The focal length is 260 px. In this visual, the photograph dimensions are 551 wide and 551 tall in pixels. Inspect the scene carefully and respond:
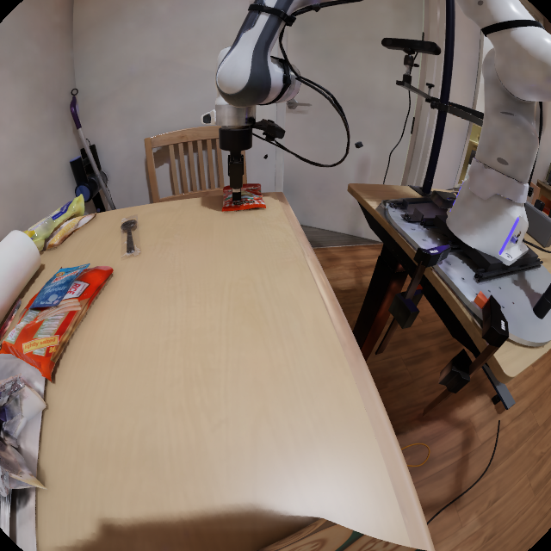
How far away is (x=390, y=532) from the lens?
127mm

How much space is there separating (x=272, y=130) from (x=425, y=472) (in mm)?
1253

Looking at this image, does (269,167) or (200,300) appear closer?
(200,300)

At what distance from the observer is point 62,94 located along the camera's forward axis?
66.4 cm

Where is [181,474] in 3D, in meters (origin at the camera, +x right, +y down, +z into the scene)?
(-0.085, 0.180, 0.173)

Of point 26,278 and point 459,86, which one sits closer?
point 26,278

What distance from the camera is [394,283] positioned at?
61.3 cm

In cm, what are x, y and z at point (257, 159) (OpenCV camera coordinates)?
(-8.9, -58.4, 120.8)

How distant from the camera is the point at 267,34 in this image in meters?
0.26

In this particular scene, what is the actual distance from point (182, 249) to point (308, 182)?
158.2 cm

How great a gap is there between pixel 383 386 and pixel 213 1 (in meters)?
1.93

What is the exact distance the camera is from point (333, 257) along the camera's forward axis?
1.76 meters

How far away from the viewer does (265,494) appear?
16.5 cm

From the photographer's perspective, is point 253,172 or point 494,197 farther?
point 253,172

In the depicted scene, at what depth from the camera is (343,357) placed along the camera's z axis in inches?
11.02

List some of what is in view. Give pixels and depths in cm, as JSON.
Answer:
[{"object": "blue packet", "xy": [49, 296], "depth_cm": 29.4}, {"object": "red snack packet", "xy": [252, 192], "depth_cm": 61.7}, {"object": "wooden chair", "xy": [195, 136], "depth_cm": 104.5}, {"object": "black plastic spoon", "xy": [126, 249], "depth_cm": 43.4}]

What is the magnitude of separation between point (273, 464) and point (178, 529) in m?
0.11

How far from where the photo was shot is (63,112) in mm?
711
